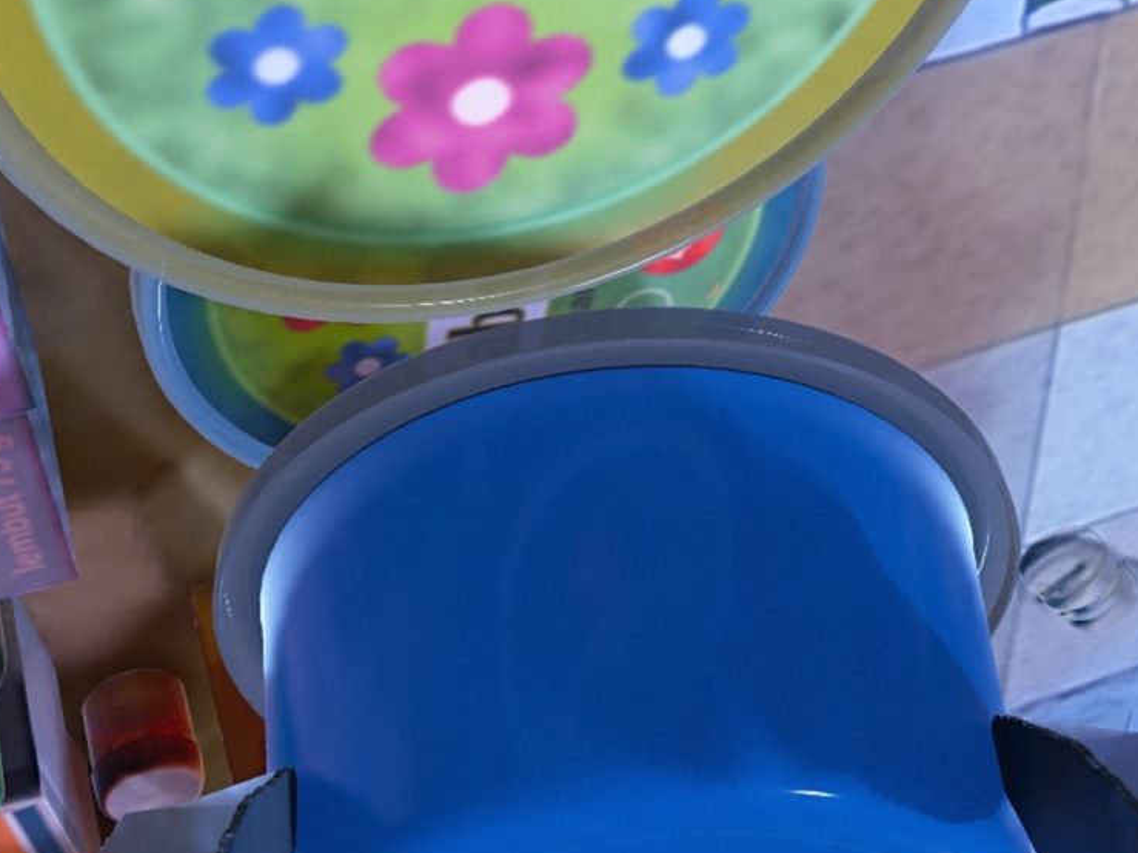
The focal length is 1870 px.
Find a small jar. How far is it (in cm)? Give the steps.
Position in the image: (133, 721)
Opposite edges: (89, 754), (192, 727)
Apparent size = √((192 − 89)² + (754 − 727)²) = 106 px
Real size ≈ 2.5 cm
Distance = focal length × real size ÷ apparent size = 1870 × 2.5 ÷ 106 = 44.1 cm
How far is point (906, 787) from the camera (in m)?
0.208
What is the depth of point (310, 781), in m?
0.223
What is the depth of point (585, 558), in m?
0.218
